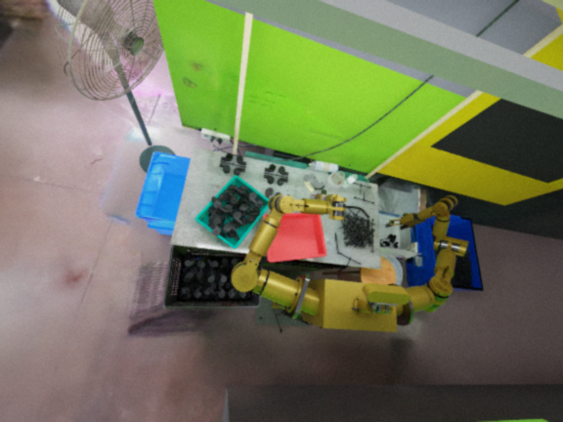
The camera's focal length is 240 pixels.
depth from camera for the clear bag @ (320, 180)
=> approx. 1.57 metres
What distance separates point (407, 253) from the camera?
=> approx. 2.07 metres
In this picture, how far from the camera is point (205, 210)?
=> approx. 1.31 metres
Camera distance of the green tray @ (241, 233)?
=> approx. 1.39 metres
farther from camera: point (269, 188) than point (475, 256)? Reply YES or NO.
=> NO
